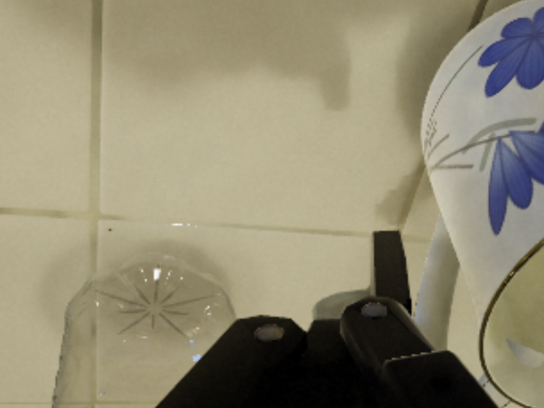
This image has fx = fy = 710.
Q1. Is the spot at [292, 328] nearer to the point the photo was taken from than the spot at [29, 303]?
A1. yes

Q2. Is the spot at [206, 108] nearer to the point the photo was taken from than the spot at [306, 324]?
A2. yes

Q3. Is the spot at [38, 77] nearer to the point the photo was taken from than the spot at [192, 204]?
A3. yes

